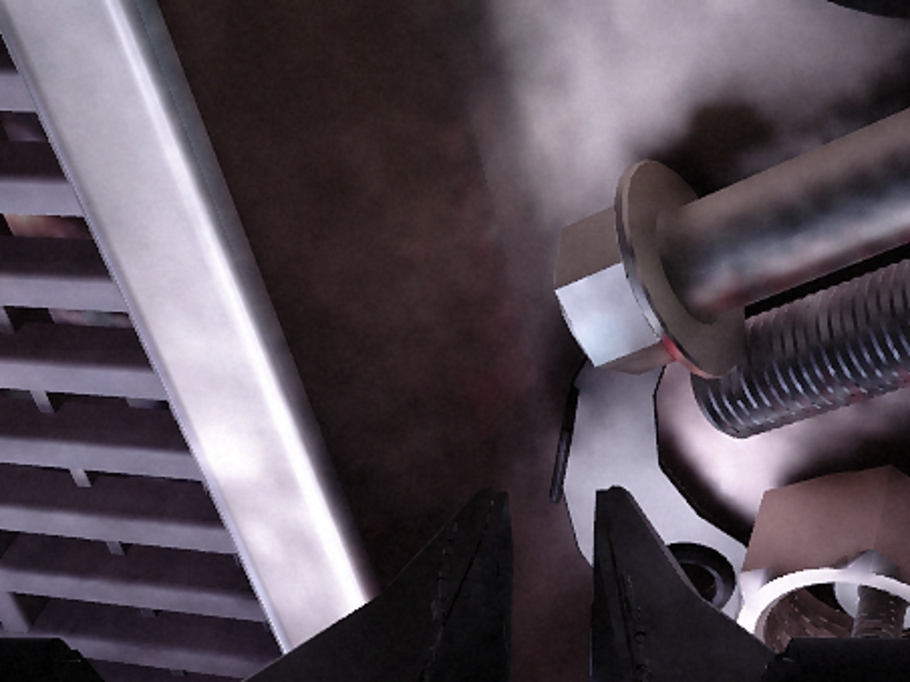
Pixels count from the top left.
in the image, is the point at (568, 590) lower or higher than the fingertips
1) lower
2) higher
1
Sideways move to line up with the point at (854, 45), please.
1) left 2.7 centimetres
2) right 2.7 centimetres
2
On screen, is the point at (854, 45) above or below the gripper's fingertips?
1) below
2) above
2
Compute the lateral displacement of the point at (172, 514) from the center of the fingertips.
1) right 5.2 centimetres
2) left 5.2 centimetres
2
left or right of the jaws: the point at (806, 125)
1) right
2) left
1
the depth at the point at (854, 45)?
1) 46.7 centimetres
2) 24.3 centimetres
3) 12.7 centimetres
3
